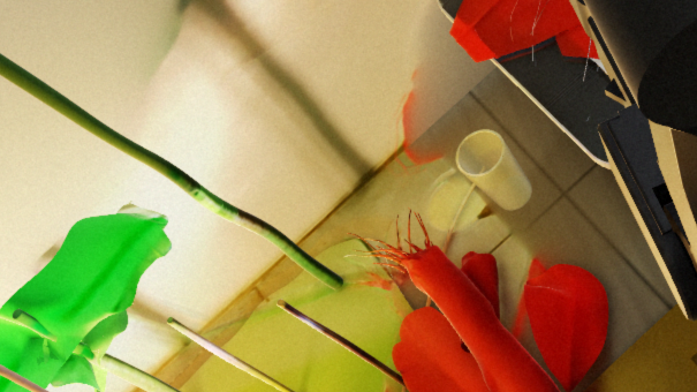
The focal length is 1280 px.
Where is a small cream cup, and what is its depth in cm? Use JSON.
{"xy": [493, 174], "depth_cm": 157.8}
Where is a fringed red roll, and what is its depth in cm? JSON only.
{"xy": [504, 381], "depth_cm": 145.5}
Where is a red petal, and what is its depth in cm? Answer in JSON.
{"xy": [565, 301], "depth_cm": 147.7}
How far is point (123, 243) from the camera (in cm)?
142.8
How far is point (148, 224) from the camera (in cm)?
142.9
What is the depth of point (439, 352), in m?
1.58
